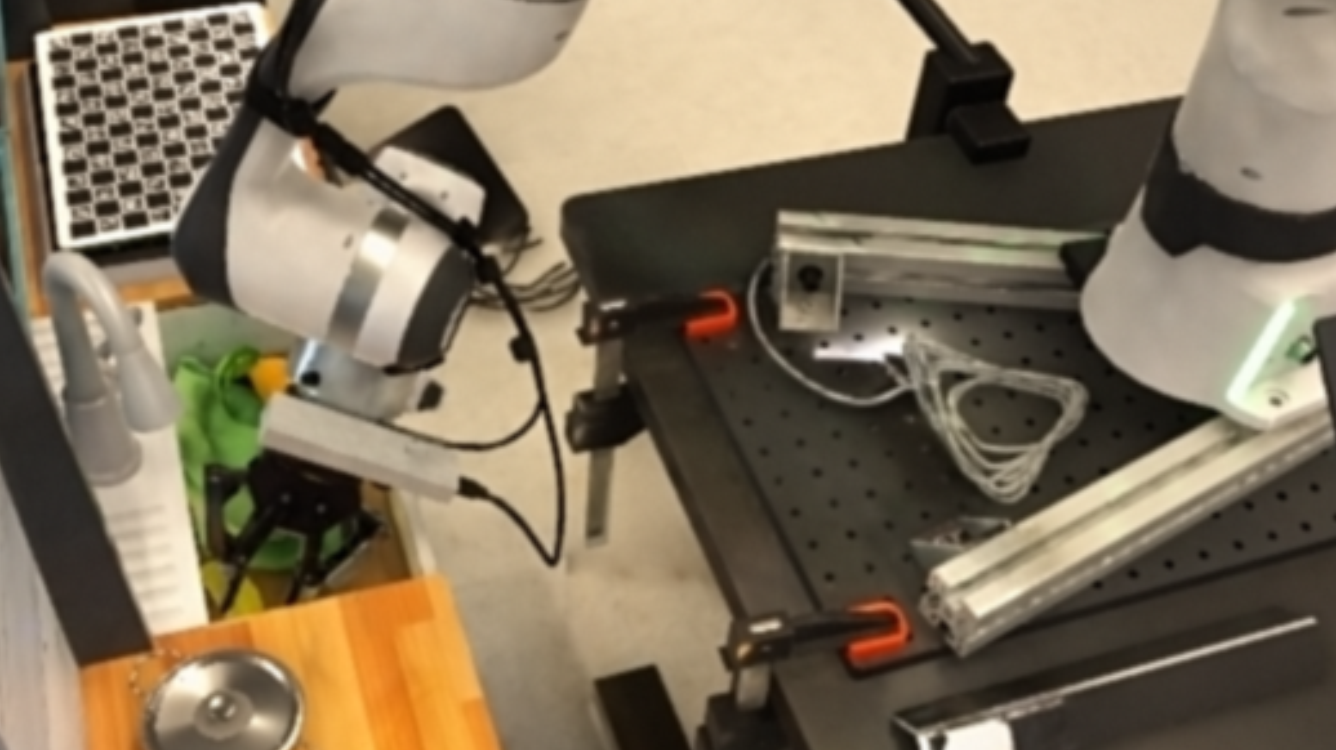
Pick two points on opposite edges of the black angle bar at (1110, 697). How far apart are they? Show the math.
Physical span: about 5.1 cm
Opposite edges: (1098, 654), (1122, 737)
Span in pixels = sqrt((1122 - 1098)^2 + (737 - 654)^2) = 86 px
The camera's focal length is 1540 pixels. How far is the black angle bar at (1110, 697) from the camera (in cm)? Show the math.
Distance from the camera = focal length * physical span / span in pixels = 1540 * 5.1 / 86 = 91.3 cm
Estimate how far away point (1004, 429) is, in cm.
99.4
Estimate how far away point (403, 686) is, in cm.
101.5
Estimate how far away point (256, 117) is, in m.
0.877
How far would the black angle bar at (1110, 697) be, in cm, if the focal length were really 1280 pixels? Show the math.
Distance from the camera = focal length * physical span / span in pixels = 1280 * 5.1 / 86 = 75.9 cm
